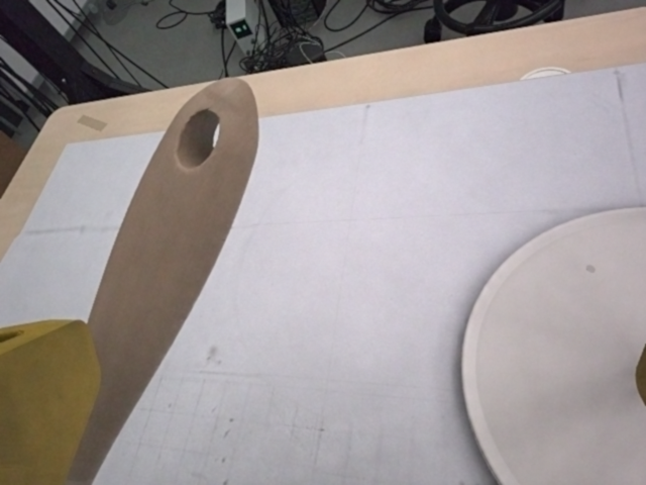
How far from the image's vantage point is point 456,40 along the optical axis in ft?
1.562

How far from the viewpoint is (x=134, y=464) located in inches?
13.42

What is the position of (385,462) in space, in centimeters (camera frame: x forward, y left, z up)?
(28.5, -3.7, -13.2)

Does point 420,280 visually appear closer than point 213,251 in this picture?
No

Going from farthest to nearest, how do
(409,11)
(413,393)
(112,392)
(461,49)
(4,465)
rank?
1. (409,11)
2. (461,49)
3. (413,393)
4. (112,392)
5. (4,465)

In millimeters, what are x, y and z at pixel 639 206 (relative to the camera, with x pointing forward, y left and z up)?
(310, -207, 23)

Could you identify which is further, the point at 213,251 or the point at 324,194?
the point at 324,194

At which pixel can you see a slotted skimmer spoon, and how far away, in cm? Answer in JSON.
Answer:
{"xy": [177, 250], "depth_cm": 10.8}

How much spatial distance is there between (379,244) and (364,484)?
16.5 cm

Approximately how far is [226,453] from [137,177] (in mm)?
314

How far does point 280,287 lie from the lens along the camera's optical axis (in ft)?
1.230

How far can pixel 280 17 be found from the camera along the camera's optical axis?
167.6cm

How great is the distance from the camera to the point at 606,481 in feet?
0.771

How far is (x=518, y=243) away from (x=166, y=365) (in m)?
0.280

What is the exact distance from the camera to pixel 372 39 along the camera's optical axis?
1.525m

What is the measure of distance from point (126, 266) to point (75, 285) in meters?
0.397

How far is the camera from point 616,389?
0.252 metres

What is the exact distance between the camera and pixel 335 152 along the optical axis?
0.428 metres
